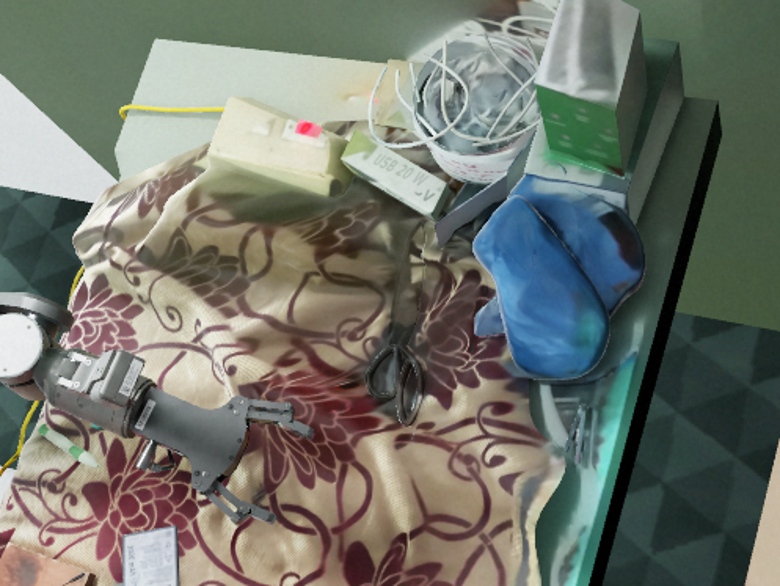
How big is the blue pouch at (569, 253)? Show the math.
Physical span ~ 16.6 cm
Edge pixels: (506, 341), (607, 202)
Span in pixels = sqrt((607 - 506)**2 + (341 - 202)**2) = 172 px
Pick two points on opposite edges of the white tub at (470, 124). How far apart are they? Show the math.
Physical span ~ 14.2 cm
Edge pixels: (455, 41), (455, 177)
Span in pixels = 177 - 41 = 136 px
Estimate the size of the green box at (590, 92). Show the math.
Physical span ~ 15.9 cm
Edge pixels: (569, 160), (620, 0)
Span in pixels = sqrt((620 - 569)**2 + (160 - 0)**2) = 168 px
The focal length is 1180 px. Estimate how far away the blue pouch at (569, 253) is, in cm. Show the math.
Depth = focal length * physical span / span in pixels = 1180 * 16.6 / 172 = 113.9 cm
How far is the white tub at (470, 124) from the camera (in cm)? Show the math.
Depth = focal length * physical span / span in pixels = 1180 * 14.2 / 136 = 123.2 cm
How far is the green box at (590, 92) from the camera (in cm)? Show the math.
Depth = focal length * physical span / span in pixels = 1180 * 15.9 / 168 = 111.7 cm
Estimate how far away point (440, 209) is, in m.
1.26
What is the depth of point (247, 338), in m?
1.26
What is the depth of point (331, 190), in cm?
130.0
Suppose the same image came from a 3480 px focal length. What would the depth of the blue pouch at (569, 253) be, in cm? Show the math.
Depth = focal length * physical span / span in pixels = 3480 * 16.6 / 172 = 335.9 cm
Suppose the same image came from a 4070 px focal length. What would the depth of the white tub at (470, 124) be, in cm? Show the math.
Depth = focal length * physical span / span in pixels = 4070 * 14.2 / 136 = 425.0 cm
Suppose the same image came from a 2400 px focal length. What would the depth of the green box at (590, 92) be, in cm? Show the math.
Depth = focal length * physical span / span in pixels = 2400 * 15.9 / 168 = 227.1 cm
